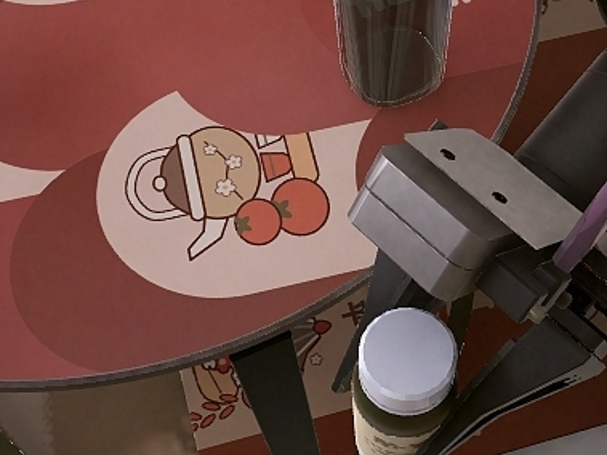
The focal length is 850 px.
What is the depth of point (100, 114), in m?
0.510
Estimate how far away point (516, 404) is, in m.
0.324
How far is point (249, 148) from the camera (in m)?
0.501
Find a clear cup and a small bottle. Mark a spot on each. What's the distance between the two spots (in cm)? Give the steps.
Clear cup: pixel (396, 29), depth: about 44.9 cm
Small bottle: pixel (422, 385), depth: about 27.4 cm
Offset across the image: about 17.9 cm
Depth offset = 44.9 - 27.4 = 17.5 cm
Distance = sqrt(offset across the image^2 + depth offset^2) = sqrt(17.9^2 + 17.5^2) = 25.0 cm
